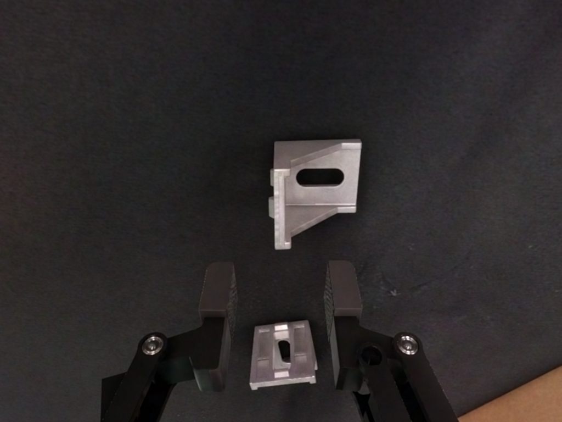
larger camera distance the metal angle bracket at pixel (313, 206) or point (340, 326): metal angle bracket at pixel (313, 206)
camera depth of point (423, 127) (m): 0.18
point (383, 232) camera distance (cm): 20
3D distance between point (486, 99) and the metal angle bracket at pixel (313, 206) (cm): 9
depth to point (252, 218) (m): 0.20
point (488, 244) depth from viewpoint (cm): 21
